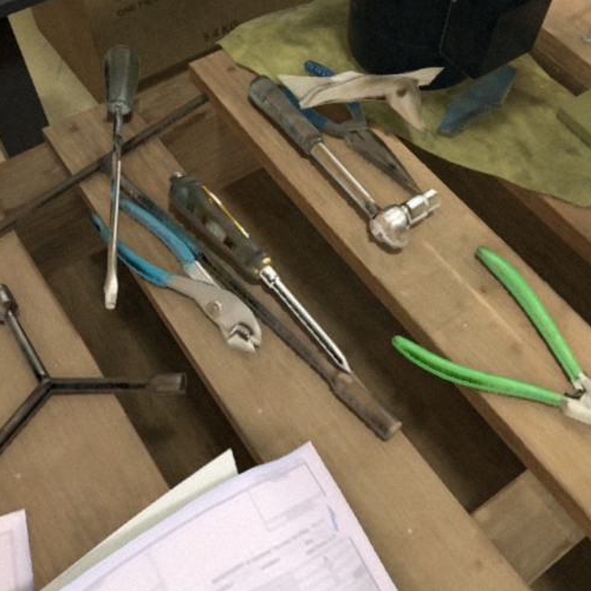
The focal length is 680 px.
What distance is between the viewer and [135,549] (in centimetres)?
35.1

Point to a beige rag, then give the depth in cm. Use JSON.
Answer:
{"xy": [407, 89], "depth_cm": 53.3}

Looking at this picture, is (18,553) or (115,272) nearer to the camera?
(18,553)

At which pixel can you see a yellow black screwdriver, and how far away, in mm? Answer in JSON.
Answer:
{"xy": [193, 208], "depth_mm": 487}

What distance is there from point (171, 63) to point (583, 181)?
0.596 metres

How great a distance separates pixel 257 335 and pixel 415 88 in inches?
9.38

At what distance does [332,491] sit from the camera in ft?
1.299

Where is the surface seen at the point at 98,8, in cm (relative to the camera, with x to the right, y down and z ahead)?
(-23.0, -33.5, 79.0)

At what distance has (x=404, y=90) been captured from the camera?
1.748 ft

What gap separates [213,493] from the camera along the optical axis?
36.4 centimetres

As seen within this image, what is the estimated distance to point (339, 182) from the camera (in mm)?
520

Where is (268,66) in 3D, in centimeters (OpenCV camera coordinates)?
(-2.3, -20.2, 59.7)

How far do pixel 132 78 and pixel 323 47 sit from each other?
0.565 ft

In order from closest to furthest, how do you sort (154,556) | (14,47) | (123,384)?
1. (154,556)
2. (123,384)
3. (14,47)

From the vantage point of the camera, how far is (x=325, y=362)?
1.461 feet

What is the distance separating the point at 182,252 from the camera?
1.599 ft

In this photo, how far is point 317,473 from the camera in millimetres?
400

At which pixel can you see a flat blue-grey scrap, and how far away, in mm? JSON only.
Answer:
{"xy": [476, 103], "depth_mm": 566}

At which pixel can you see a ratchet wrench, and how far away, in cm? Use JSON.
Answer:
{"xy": [302, 131], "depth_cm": 53.7}

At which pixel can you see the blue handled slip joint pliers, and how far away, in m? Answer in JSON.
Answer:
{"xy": [233, 324], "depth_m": 0.459}

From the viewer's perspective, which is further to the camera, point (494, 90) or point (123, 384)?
point (494, 90)

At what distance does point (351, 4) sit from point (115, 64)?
8.01 inches
